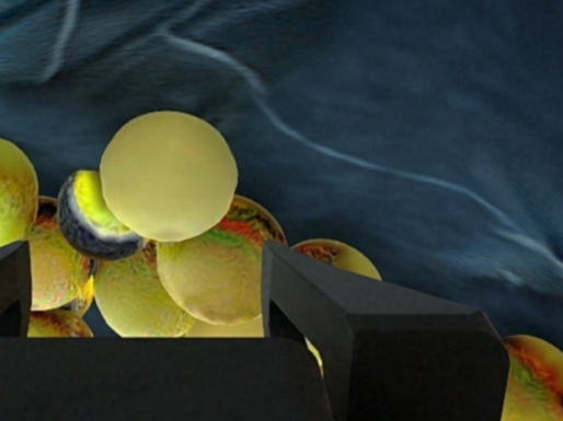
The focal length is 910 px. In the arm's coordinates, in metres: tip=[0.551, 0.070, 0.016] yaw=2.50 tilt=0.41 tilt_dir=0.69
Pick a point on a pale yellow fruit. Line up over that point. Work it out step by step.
Pale yellow fruit: pixel (196, 171)
Where the gripper would land: (152, 224)
Offset right in the picture ≈ 0.010 m
Offset up in the picture ≈ 0.012 m
Picture right, in the arm's axes = (cos(yaw), sin(yaw)) = (cos(2.50), sin(2.50)) = (-0.801, 0.598)
Picture up, in the arm's axes = (-sin(yaw), cos(yaw)) = (-0.598, -0.801)
Move = offset right × picture right + offset up × picture up = 0.010 × (-0.801, 0.598) + 0.012 × (-0.598, -0.801) = (-0.015, -0.004) m
Goal = tip + move = (0.551, 0.070) + (-0.015, -0.004) = (0.536, 0.066) m
Distance to move = √((-0.015)² + (-0.004)²) = 0.016 m
Already lined up (within 0.02 m)? 0.016 < 0.02, so yes
